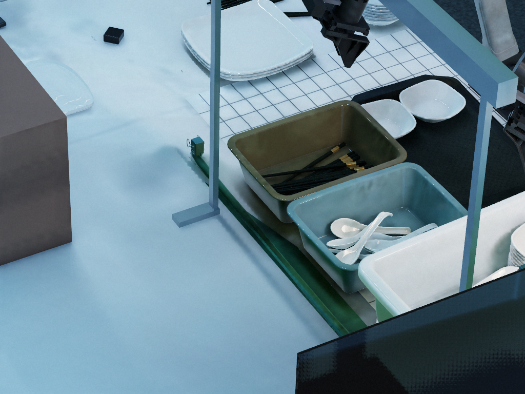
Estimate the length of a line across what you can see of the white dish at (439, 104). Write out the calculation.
Real span ≈ 11.5 cm
Opposite edges: (408, 110), (457, 91)
Span in pixels = √((457 − 408)² + (110 − 91)²) = 53 px
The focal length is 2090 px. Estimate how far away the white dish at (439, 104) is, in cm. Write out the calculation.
Depth = focal length × real span ÷ span in pixels = 2090 × 11.5 ÷ 53 = 453.5 cm
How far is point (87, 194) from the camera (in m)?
4.141
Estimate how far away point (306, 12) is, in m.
4.650
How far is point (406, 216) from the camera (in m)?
4.102
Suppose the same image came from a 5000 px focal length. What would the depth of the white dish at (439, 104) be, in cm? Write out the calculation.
Depth = focal length × real span ÷ span in pixels = 5000 × 11.5 ÷ 53 = 1084.9 cm
